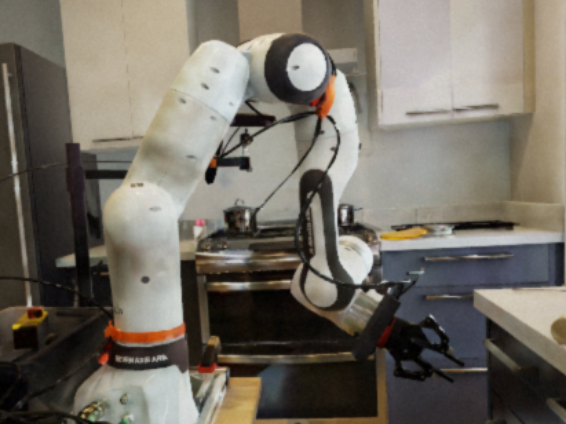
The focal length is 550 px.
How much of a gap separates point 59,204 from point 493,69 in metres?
2.000

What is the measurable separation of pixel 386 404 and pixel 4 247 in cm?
166.8

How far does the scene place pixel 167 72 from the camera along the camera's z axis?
256.2 cm

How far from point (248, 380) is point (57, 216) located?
1.547 m

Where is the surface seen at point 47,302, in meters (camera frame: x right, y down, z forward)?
(-0.975, 0.373, 2.181)

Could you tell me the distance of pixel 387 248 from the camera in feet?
7.415

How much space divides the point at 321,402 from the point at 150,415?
1.568m

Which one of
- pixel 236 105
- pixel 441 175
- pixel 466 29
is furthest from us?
pixel 441 175

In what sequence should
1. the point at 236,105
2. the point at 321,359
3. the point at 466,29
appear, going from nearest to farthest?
the point at 236,105
the point at 321,359
the point at 466,29

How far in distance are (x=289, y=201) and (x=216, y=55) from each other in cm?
208.7

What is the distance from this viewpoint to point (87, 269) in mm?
1131

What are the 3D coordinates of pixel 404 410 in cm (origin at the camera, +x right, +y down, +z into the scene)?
(50.3, 83.2, 231.0)

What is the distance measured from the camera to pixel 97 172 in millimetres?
1364

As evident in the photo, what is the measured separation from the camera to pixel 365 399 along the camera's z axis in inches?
88.11

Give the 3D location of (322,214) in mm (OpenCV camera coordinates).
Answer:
(67, 4, 948)

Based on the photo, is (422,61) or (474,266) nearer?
(474,266)

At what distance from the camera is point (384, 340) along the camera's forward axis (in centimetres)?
106.1

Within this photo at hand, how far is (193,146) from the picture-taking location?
2.695 feet

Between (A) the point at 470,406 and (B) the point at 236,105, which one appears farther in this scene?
(A) the point at 470,406

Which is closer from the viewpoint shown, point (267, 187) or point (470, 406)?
point (470, 406)

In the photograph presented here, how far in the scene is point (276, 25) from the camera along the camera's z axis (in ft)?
8.504

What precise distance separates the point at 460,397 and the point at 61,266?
176.3 centimetres

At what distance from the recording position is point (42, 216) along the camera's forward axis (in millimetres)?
2194
